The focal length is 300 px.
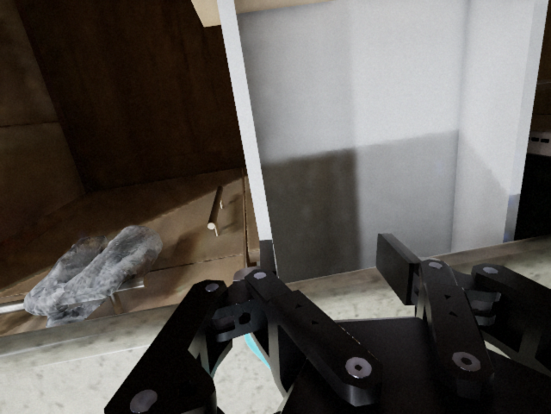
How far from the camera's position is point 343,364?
69 mm

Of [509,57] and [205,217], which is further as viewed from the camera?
[205,217]

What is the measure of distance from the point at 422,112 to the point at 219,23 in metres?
0.240

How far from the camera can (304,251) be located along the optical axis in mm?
377

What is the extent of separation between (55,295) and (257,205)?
0.219 meters

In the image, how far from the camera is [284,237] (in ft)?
1.205

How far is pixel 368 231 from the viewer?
0.378 meters

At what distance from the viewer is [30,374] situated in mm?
238

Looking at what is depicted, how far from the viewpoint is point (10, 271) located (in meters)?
0.465

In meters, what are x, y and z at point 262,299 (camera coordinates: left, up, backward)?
(0.005, -0.032, -0.103)

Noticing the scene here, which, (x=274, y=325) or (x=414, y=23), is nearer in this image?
(x=274, y=325)

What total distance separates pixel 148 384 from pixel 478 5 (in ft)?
1.305

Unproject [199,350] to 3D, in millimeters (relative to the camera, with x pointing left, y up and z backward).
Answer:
(23, -44, -90)

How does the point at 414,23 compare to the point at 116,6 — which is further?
the point at 116,6

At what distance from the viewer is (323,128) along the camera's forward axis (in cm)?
32.9

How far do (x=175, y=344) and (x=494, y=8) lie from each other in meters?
0.372

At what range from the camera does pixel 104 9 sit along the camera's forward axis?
86.2cm

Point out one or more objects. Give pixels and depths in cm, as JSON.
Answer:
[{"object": "grey towel", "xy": [78, 287], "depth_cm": 29.6}]
